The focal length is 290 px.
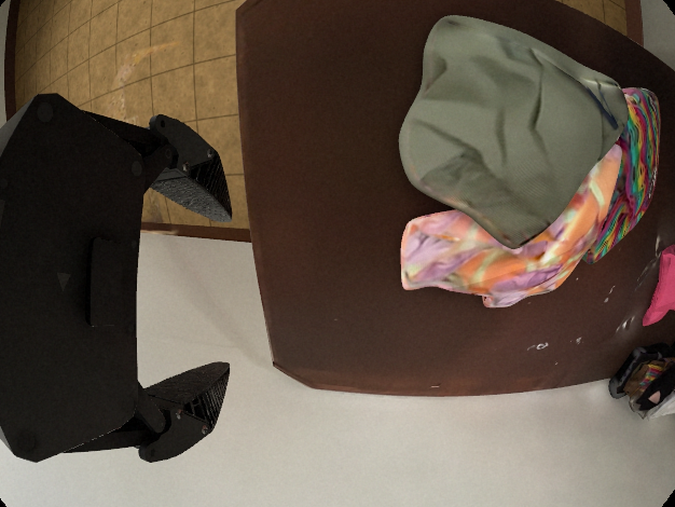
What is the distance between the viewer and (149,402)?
7.9 centimetres

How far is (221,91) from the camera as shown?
1.082 metres

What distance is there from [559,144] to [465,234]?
0.540ft

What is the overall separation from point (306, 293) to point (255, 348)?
0.360 m

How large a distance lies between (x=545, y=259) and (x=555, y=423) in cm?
53.3

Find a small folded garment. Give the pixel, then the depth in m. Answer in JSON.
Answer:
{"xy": [628, 386], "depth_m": 0.450}

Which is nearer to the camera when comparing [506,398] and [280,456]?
[280,456]

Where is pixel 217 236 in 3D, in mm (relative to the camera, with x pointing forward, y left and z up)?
(1314, 588, 82)

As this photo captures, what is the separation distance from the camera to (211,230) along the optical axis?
1379 millimetres

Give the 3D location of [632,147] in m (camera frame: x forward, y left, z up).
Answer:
(0.208, -0.382, 0.136)

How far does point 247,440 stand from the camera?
495 mm

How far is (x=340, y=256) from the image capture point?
0.442 metres

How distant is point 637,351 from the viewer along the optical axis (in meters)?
0.441

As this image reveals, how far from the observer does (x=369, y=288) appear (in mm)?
464

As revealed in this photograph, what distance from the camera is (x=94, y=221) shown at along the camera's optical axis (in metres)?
0.051

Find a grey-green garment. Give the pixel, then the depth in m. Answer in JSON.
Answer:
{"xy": [526, 124], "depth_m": 0.237}

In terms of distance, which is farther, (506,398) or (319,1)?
(506,398)

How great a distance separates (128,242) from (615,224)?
19.55 inches

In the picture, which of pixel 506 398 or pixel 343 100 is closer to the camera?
pixel 343 100
